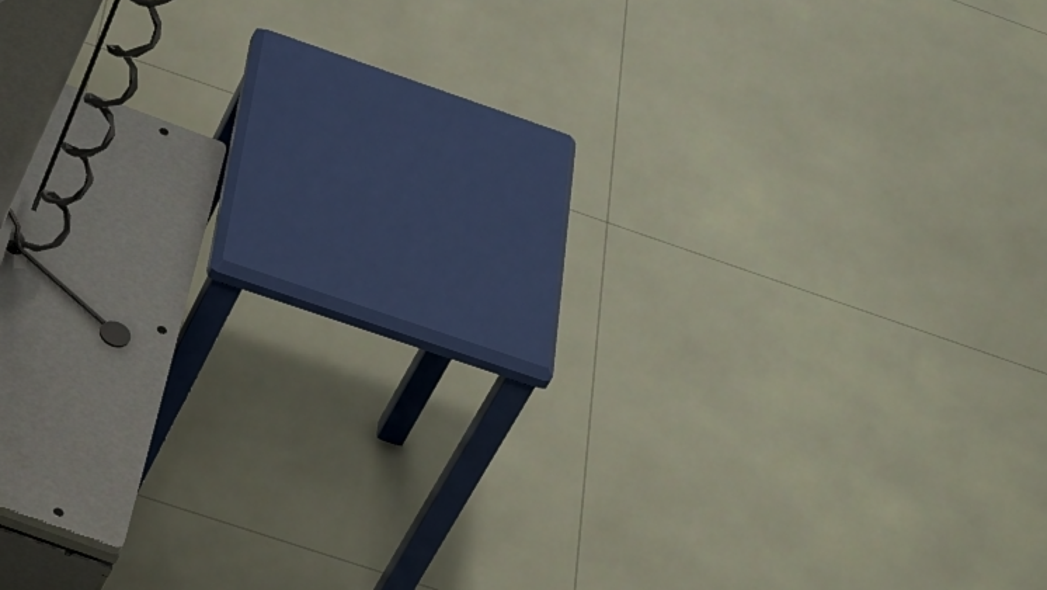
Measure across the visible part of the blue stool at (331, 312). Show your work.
Actual size ≈ 32.8 cm
Opposite edges: (206, 269), (545, 387)
Apparent size = √((545 − 206)² + (387 − 269)²) = 359 px
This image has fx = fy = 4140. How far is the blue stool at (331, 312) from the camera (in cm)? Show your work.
Depth = focal length × actual size / apparent size = 4140 × 32.8 / 359 = 378.3 cm
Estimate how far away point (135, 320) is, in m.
3.65
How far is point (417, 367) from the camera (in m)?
4.18
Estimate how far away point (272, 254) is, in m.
3.71
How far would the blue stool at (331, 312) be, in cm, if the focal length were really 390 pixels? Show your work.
Depth = focal length × actual size / apparent size = 390 × 32.8 / 359 = 35.6 cm
